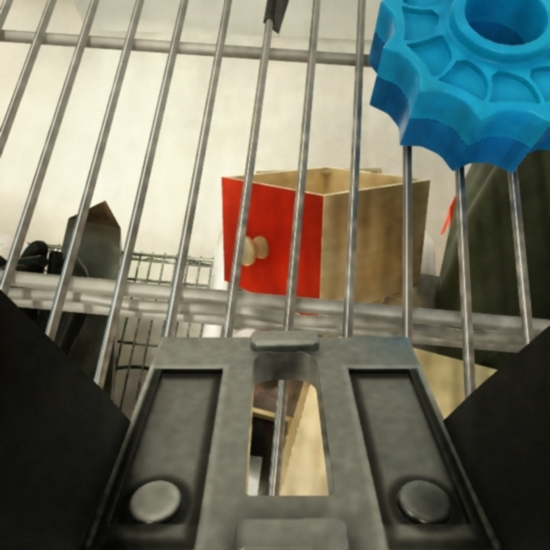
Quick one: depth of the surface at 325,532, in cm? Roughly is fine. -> Approximately 5 cm.
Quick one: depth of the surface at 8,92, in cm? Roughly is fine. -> Approximately 109 cm.
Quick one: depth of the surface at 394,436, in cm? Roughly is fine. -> Approximately 6 cm.
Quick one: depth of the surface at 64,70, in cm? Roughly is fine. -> Approximately 112 cm.
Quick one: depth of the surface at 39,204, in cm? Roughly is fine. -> Approximately 99 cm.
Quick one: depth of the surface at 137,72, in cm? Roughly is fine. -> Approximately 111 cm.
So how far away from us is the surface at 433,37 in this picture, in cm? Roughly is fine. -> Roughly 17 cm.
